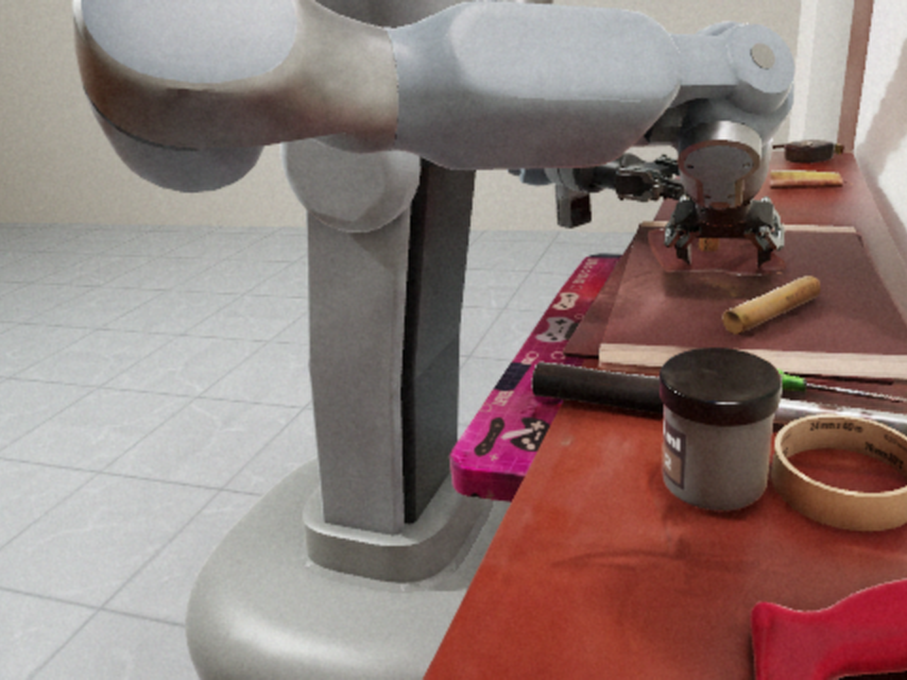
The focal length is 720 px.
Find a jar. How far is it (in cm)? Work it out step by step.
Position in the image: (701, 469)
Endpoints: (663, 455), (769, 464)
Span in pixels = √((769 − 663)² + (464 − 455)²) = 106 px
True span ≈ 6.4 cm
Depth = focal length × true span / span in pixels = 720 × 6.4 / 106 = 43.5 cm
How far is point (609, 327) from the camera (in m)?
0.68
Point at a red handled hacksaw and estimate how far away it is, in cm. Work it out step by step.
Position in the image: (783, 635)
Endpoints: (875, 585), (890, 672)
Span in pixels = √((890 − 875)² + (672 − 585)²) = 88 px
True span ≈ 4.0 cm
Depth = focal length × true span / span in pixels = 720 × 4.0 / 88 = 32.7 cm
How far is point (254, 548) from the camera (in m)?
1.07
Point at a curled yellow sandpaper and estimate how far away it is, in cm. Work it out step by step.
Position in the image: (800, 182)
Endpoints: (771, 179), (842, 179)
Span in pixels = 842 − 771 = 71 px
True span ≈ 10.4 cm
Depth = focal length × true span / span in pixels = 720 × 10.4 / 71 = 105.5 cm
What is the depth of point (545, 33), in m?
0.42
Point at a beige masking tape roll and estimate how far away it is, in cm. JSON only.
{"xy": [866, 514], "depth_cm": 41.7}
